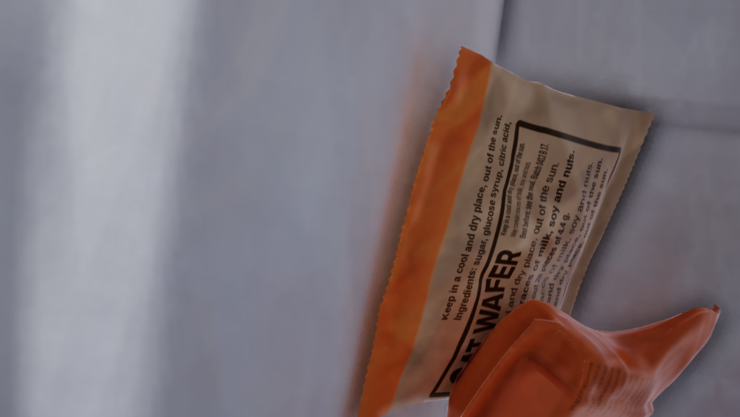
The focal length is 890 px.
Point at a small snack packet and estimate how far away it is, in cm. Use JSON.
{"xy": [479, 243], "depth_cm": 18.7}
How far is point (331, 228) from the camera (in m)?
0.159
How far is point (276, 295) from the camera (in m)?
0.145
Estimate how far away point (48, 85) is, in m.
0.092
